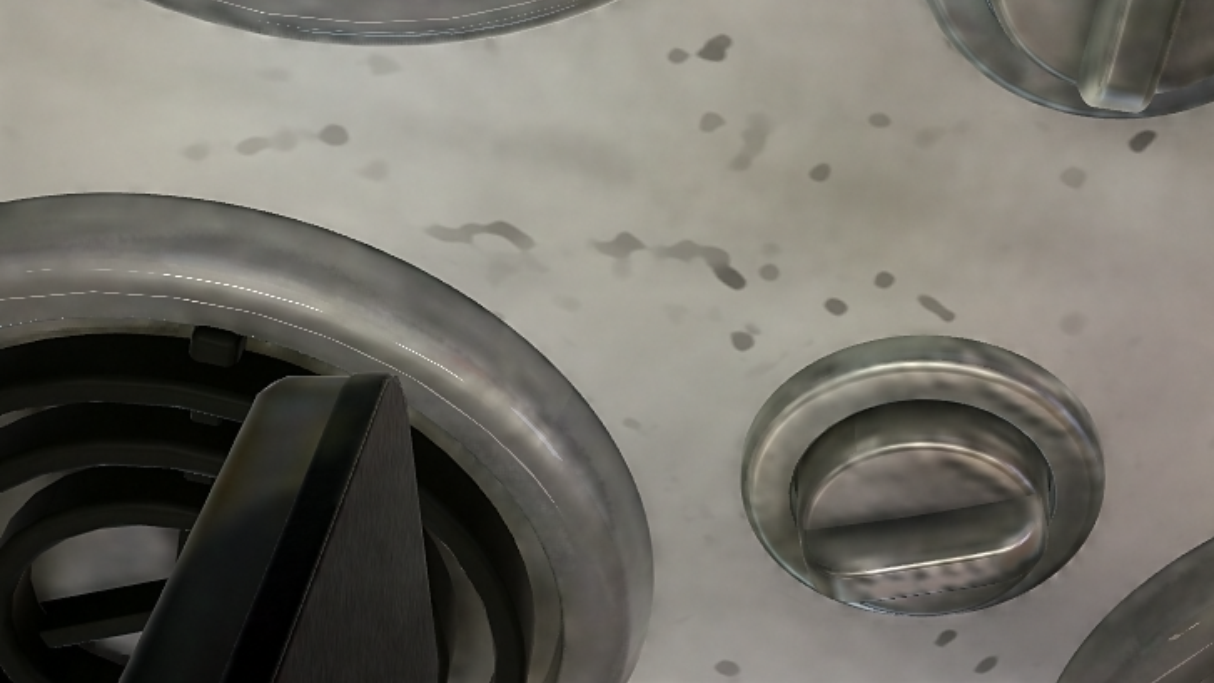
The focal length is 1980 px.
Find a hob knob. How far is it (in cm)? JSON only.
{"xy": [939, 475], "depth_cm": 27.7}
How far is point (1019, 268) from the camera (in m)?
0.271
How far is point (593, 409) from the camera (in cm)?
28.7
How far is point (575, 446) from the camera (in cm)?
28.2
